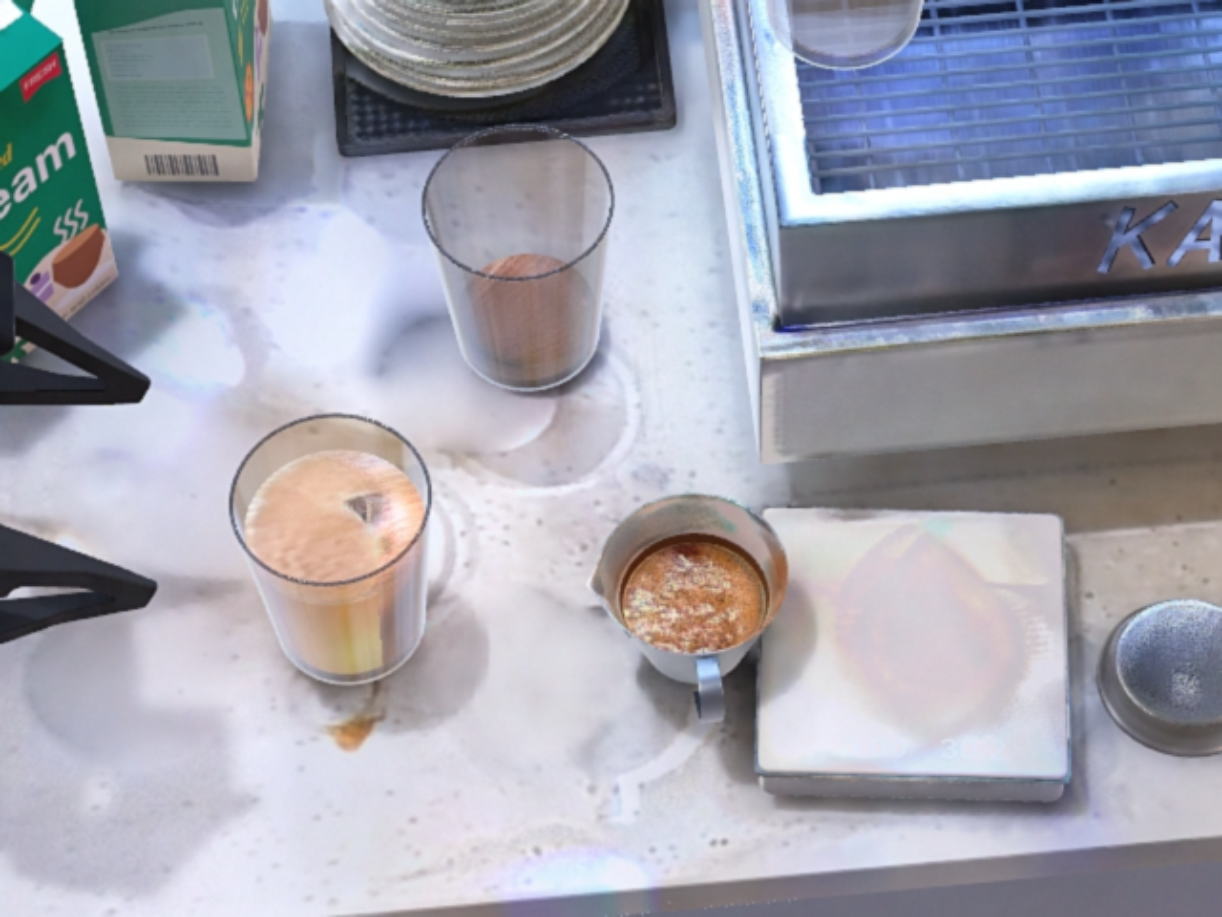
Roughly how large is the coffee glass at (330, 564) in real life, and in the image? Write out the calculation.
True size ≈ 11.0 cm
Opposite edges: (330, 412), (330, 682)
Size in the image = 682 - 412 = 270 px
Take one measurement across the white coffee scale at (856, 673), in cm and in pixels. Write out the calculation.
True size ≈ 12.0 cm
Opposite edges: (758, 650), (1066, 657)
Size in the image = sqrt((1066 - 758)^2 + (657 - 650)^2) = 308 px
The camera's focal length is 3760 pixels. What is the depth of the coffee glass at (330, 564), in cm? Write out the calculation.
Distance = focal length * true size / size in the image = 3760 * 11.0 / 270 = 153.2 cm
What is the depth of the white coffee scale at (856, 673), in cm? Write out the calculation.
Distance = focal length * true size / size in the image = 3760 * 12.0 / 308 = 146.5 cm
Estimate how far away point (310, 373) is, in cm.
157.7
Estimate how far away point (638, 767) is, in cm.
147.2
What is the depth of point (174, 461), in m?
1.555
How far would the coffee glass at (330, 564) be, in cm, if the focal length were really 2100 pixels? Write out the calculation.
Distance = focal length * true size / size in the image = 2100 * 11.0 / 270 = 85.6 cm
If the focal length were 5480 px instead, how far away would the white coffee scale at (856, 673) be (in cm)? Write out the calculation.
Distance = focal length * true size / size in the image = 5480 * 12.0 / 308 = 213.5 cm
